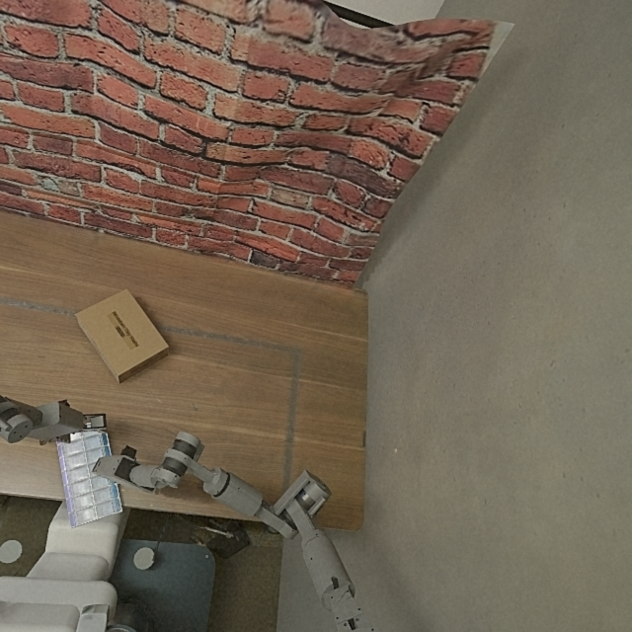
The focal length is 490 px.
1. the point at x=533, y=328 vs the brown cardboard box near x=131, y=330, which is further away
The brown cardboard box near x=131, y=330
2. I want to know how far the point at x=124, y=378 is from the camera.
1.29 meters
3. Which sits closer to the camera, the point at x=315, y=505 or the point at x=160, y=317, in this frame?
The point at x=315, y=505
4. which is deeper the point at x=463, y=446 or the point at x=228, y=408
The point at x=228, y=408
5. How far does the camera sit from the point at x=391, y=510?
1.21 meters
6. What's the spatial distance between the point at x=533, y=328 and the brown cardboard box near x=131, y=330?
0.97 meters
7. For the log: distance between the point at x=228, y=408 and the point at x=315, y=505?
0.44 meters
